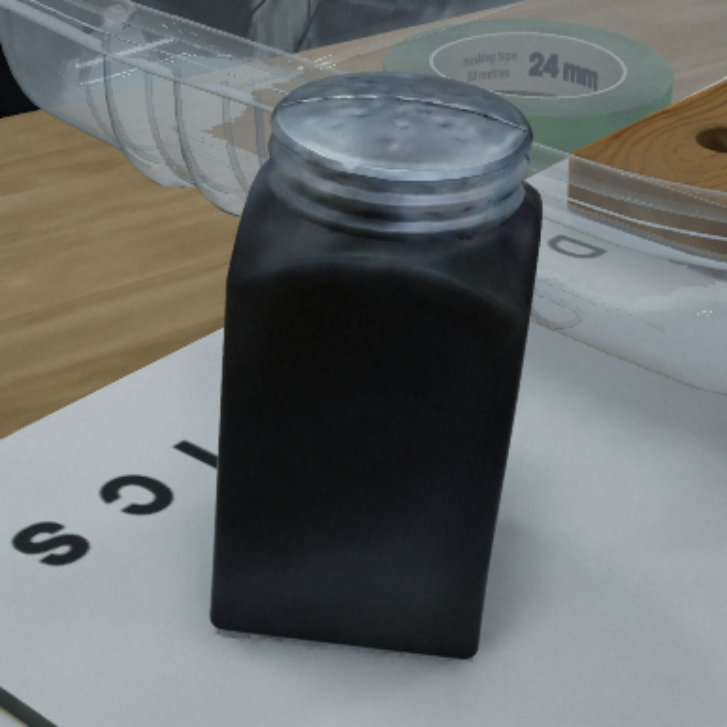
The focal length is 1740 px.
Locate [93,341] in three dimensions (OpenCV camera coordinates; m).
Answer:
(-0.081, -0.006, 0.517)

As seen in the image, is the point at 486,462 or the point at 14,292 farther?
the point at 14,292

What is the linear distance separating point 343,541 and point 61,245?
37.8cm

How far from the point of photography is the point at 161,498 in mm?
248

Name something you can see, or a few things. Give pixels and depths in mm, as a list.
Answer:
- black salt shaker (405,236): 193 mm

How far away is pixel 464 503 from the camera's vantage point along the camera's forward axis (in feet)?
0.681

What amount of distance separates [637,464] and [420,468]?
6.5 centimetres

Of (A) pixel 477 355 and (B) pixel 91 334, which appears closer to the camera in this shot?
(A) pixel 477 355

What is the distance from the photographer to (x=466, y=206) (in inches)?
7.61

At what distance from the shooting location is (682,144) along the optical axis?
331 millimetres

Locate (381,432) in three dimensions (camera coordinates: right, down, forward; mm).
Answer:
(2, 8, 204)

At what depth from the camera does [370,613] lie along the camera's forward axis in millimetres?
217

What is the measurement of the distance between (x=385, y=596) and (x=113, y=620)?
36 mm

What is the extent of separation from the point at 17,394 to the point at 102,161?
165mm

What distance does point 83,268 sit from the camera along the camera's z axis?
1.833 ft

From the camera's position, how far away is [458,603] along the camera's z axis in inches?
8.47

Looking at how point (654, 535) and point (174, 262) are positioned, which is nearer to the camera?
point (654, 535)

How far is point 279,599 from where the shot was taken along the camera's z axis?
218 millimetres
